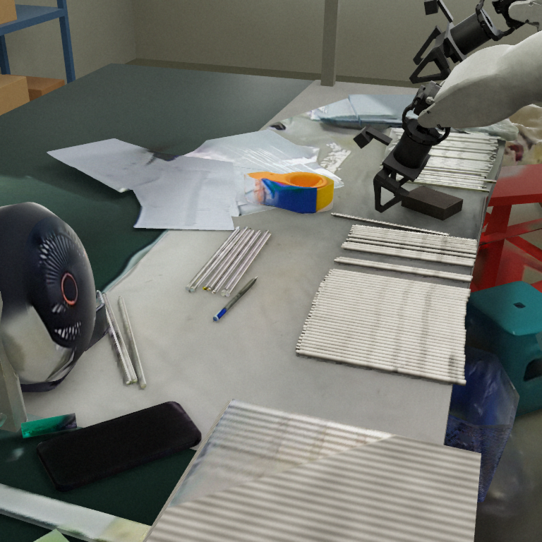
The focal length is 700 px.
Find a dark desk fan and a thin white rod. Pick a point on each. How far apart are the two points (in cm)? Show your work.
Dark desk fan: pixel (35, 336), depth ≈ 78.9 cm
Thin white rod: pixel (347, 353), depth ≈ 95.5 cm
Gap across the image ≈ 37.2 cm
Depth gap = 95.5 − 78.9 = 16.6 cm
Distance = √(gap across the image² + depth gap²) = √(37.2² + 16.6²) = 40.7 cm
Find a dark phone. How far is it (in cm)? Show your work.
Location: (125, 442)
Edges: (45, 469), (190, 417)
Span in the image = √((190 − 45)² + (469 − 417)²) = 154 px
Real span ≈ 17.1 cm
Depth = focal length × real span ÷ span in the image = 700 × 17.1 ÷ 154 = 77.7 cm
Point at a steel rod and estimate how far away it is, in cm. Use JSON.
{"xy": [370, 221], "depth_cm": 132.9}
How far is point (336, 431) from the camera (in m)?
0.63
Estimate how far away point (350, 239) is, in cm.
125.8
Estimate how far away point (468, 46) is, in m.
1.31
